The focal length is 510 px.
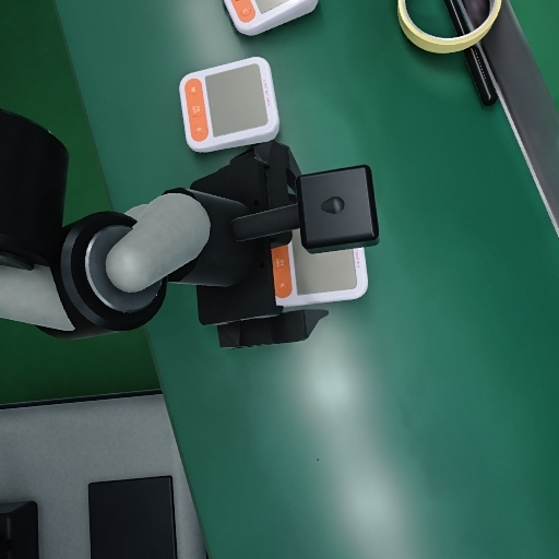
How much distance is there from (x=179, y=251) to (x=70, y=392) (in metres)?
1.01

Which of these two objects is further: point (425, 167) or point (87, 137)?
point (87, 137)

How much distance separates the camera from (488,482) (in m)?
0.40

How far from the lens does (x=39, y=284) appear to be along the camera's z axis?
0.22 metres

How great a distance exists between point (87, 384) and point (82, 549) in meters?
0.35

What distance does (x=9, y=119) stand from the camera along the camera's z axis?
0.20 metres

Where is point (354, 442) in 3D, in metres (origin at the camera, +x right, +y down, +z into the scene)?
(0.060, 0.130, 0.408)

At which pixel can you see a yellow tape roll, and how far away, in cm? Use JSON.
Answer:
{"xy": [456, 44], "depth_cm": 42.5}

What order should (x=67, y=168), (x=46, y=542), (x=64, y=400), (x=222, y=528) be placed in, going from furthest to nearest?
(x=64, y=400), (x=46, y=542), (x=222, y=528), (x=67, y=168)

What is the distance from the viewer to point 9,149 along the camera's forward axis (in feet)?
0.67

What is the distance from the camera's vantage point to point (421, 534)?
396mm

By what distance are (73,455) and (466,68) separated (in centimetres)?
86.3

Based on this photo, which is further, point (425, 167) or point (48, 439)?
point (48, 439)

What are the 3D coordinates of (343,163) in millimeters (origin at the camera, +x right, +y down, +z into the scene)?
(55, -100, 442)

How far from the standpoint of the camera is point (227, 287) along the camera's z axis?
0.33m

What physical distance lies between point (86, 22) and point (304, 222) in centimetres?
34.3

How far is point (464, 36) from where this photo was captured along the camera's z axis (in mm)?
425

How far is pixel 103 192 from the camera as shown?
3.940 feet
